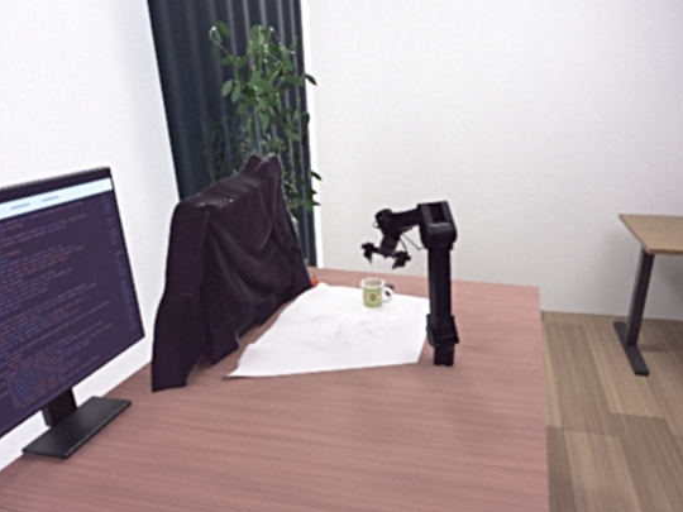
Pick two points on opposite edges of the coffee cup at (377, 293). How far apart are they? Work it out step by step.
Actual size ≈ 11.1 cm
Opposite edges: (361, 293), (393, 293)
Size in the image = 393 - 361 = 32 px
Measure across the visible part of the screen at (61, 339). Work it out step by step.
Actual size ≈ 61.1 cm
Opposite edges: (61, 174), (61, 458)
Size in the image = 458 - 174 = 284 px
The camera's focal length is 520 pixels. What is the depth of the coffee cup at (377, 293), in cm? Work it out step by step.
Distance from the camera = focal length * actual size / size in the image = 520 * 11.1 / 32 = 180.4 cm
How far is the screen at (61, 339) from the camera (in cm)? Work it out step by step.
Distance from the camera = focal length * actual size / size in the image = 520 * 61.1 / 284 = 111.9 cm
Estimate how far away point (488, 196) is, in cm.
344.1
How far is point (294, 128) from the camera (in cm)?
238.2
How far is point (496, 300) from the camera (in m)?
1.910
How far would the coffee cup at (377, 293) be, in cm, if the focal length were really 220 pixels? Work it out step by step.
Distance from the camera = focal length * actual size / size in the image = 220 * 11.1 / 32 = 76.3 cm
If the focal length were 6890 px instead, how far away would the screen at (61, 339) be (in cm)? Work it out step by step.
Distance from the camera = focal length * actual size / size in the image = 6890 * 61.1 / 284 = 1482.3 cm
